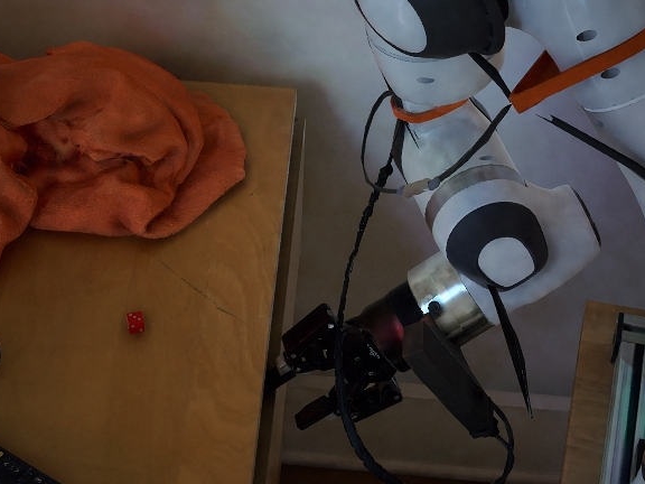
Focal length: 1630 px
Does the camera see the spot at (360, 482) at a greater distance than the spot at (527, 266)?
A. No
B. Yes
B

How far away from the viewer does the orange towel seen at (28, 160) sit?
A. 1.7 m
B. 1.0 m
A

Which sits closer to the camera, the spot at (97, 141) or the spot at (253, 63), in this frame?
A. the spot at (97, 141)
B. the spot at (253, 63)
A

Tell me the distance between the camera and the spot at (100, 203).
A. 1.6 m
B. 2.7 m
A

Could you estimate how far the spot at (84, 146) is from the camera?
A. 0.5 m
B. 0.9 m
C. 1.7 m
C

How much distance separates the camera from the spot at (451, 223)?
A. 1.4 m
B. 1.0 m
A

